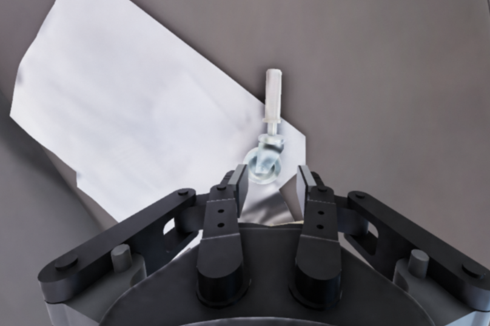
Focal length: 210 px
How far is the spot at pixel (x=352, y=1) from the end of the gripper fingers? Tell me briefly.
17.8 cm away.
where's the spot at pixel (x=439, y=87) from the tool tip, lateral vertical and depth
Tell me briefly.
Estimate: 16.5 cm right, 6.6 cm up and 7.4 cm forward.
